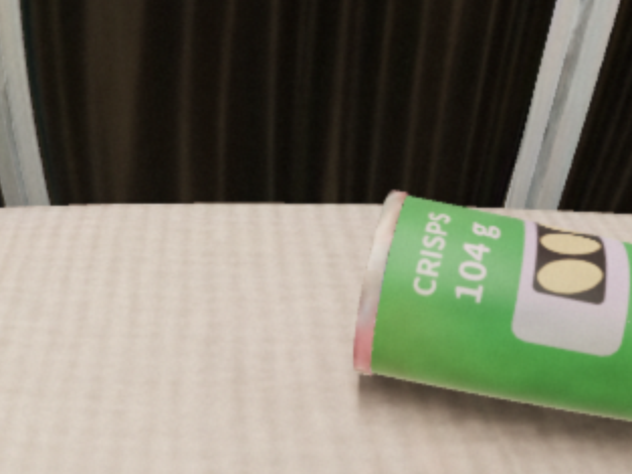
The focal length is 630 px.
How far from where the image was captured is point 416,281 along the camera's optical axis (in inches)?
7.56

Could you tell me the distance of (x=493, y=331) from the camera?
18.7 cm

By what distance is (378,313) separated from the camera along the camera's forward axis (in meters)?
0.195

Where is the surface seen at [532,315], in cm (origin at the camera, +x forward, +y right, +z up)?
(18.4, 6.6, -2.4)

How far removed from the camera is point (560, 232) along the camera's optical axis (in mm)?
201

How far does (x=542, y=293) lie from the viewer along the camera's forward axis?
0.185 m

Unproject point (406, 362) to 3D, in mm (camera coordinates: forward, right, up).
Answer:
(200, 29, -41)

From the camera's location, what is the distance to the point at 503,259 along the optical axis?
0.626ft

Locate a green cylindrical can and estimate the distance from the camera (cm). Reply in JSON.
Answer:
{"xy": [455, 283], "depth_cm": 19.0}

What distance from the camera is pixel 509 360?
0.188 meters

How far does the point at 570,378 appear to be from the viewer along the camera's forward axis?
0.607 feet
